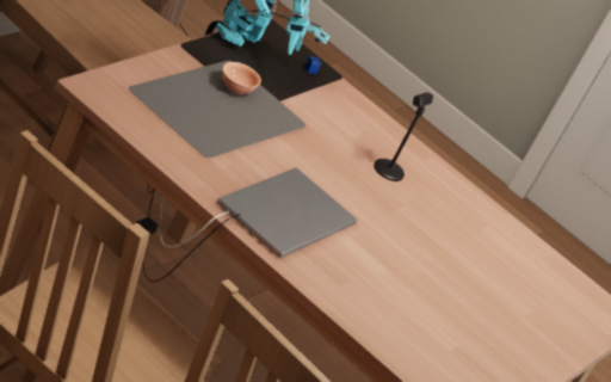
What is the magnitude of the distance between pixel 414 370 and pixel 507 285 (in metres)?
0.51

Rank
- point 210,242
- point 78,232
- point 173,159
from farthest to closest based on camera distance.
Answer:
point 210,242, point 173,159, point 78,232

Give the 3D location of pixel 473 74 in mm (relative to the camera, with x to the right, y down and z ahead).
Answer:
(588, -408, 6291)

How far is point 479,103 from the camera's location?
630.6 cm

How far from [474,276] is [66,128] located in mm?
1064

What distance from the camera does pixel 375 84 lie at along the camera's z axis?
6.50 meters

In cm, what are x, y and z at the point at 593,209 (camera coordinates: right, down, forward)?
(98.4, 6.3, 612.6)

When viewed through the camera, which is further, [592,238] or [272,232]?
[592,238]

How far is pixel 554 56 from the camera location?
607.9cm

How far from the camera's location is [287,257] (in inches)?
162.73

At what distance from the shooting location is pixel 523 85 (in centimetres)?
618.0

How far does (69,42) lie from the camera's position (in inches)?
200.05

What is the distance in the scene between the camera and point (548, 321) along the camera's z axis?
14.261 feet

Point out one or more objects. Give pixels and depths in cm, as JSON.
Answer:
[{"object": "orange bowl", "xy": [236, 84], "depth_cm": 455.0}, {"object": "grey place mat", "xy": [214, 123], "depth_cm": 444.9}, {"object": "laptop", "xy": [282, 205], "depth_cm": 426.0}]

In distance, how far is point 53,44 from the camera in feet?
16.72

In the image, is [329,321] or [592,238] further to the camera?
[592,238]

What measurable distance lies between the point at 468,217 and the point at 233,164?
64.7cm

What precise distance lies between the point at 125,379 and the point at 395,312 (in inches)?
25.01
